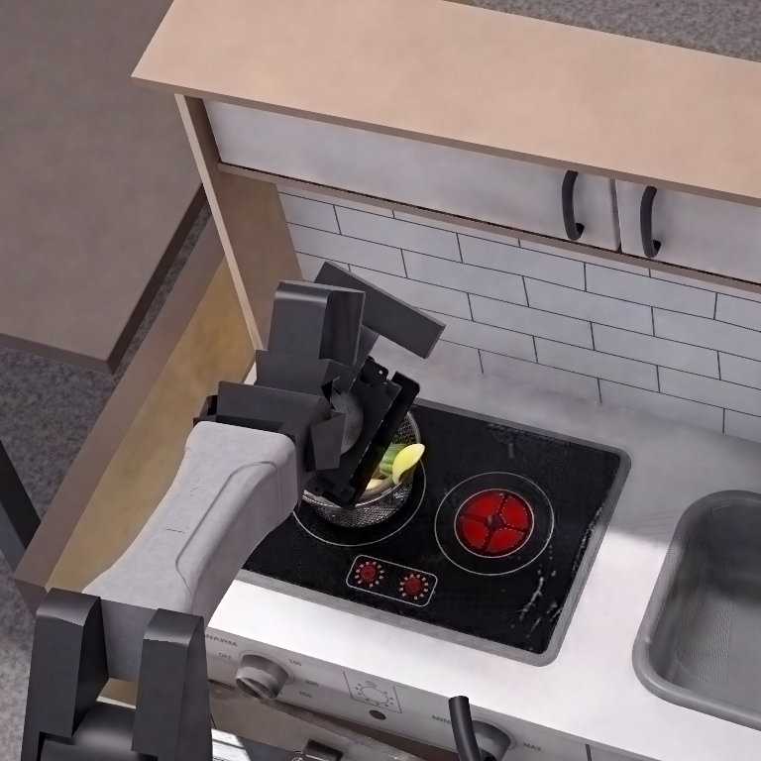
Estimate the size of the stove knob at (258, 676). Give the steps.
Real span ≈ 3.7 cm
Edge pixels: (238, 668), (283, 687)
Span in the image = √((283 − 238)² + (687 − 668)²) = 49 px
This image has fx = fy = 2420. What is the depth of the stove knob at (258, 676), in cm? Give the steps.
Depth = focal length × real span ÷ span in the image = 2420 × 3.7 ÷ 49 = 182.7 cm
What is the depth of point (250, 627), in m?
1.827
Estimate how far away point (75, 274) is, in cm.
204.4
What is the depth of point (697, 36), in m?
2.998
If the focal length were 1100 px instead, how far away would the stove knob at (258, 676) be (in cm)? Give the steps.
Depth = focal length × real span ÷ span in the image = 1100 × 3.7 ÷ 49 = 83.1 cm
